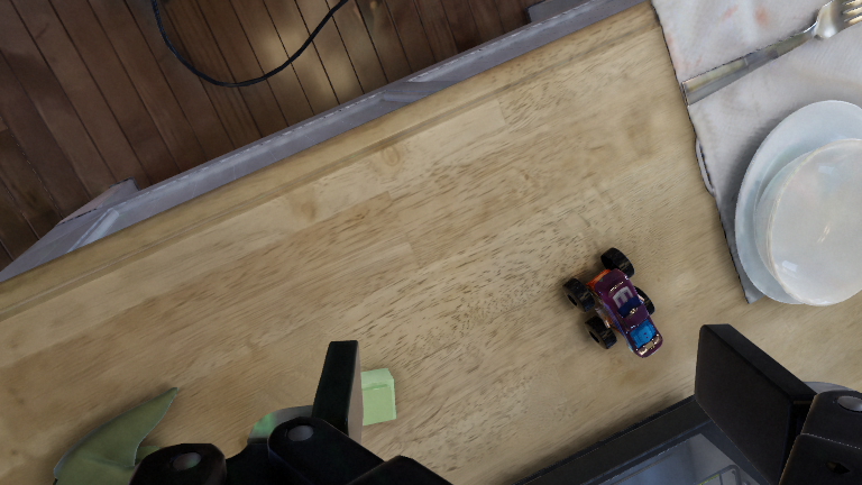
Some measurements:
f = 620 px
For alignment with the silver fork @ (745, 65), would you move the gripper left or right? Answer: right
For alignment with the toy monster truck @ (614, 312), would you move the gripper left or right? Answer: right
For alignment with pixel (117, 273), would you move the gripper left or right? Answer: left
For alignment with pixel (588, 194), would you move the gripper left or right? Answer: right
For alignment with pixel (593, 237), would you move the gripper left or right? Answer: right
